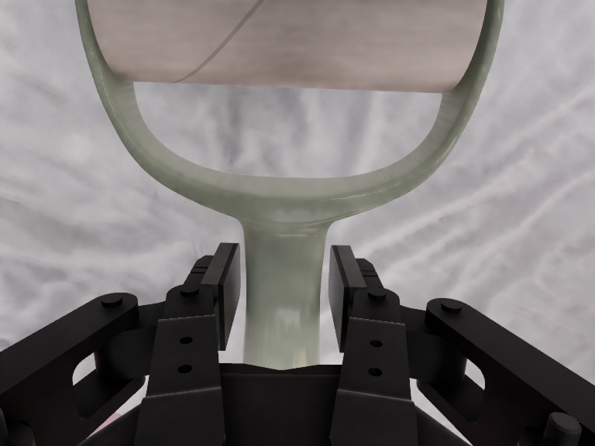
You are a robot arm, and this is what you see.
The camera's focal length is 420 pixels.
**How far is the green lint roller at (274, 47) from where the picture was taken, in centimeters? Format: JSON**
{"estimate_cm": 11.2}

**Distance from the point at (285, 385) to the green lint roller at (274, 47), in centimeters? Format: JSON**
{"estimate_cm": 8.4}

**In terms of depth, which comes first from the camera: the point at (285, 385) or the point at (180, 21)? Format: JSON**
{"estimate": "point at (285, 385)"}

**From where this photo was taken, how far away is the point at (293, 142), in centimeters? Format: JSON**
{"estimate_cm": 23.3}

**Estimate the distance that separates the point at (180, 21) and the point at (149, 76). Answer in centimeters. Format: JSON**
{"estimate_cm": 2.2}

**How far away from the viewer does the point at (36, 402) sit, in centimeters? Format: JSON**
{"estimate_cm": 8.2}

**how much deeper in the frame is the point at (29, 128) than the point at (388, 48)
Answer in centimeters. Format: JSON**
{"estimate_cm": 11.2}

